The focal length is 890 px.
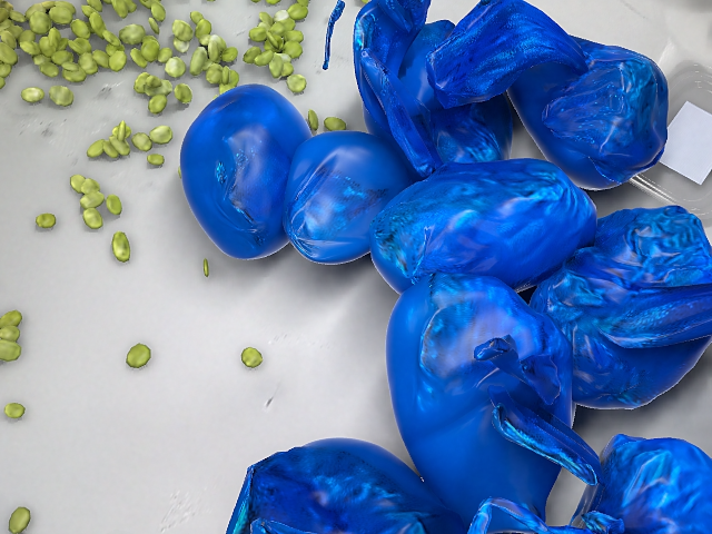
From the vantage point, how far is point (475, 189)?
0.69 m

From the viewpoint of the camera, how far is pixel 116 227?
82.8 centimetres

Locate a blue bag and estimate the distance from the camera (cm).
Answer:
(481, 347), 51.3 cm

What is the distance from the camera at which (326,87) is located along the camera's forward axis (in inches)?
35.32

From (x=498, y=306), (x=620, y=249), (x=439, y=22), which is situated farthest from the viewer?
(x=439, y=22)

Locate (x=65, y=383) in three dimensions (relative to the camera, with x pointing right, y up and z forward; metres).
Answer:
(-0.249, -0.100, 0.760)

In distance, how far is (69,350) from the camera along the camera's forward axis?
0.77 metres

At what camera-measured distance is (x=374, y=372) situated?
0.76 meters

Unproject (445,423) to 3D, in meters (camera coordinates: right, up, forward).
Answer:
(0.064, -0.112, 0.635)

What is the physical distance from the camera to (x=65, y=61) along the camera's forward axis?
0.91 metres

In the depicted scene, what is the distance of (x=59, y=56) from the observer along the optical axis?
2.983 ft

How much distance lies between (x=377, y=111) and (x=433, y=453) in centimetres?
26.8

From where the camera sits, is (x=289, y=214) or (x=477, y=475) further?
(x=289, y=214)

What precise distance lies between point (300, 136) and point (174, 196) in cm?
15.2

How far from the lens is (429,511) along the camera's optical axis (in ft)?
2.00

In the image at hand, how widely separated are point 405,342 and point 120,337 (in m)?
0.27

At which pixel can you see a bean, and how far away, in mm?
[140, 358], 761 mm

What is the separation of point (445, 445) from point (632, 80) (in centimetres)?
35.4

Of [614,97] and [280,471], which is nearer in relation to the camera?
[280,471]
